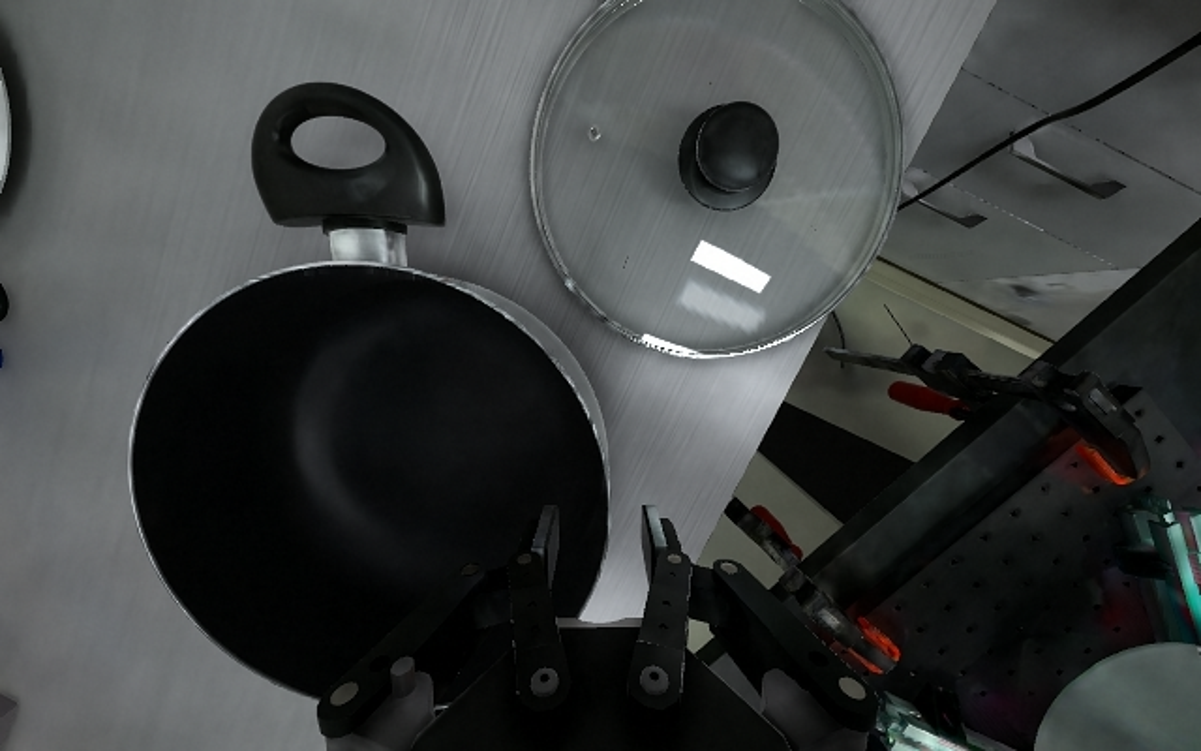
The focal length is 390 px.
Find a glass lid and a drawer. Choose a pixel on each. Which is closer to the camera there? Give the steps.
Glass lid: at (676, 250), depth: about 25.0 cm
Drawer: at (971, 243), depth: about 80.7 cm
Compare the depths: 25.0 < 80.7
Answer: glass lid
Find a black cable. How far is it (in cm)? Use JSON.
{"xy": [1025, 132], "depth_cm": 45.0}
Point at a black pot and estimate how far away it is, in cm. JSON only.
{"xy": [340, 442], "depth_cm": 30.0}
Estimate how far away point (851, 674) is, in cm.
9.9
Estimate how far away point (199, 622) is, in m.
0.211
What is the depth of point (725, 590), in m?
0.132
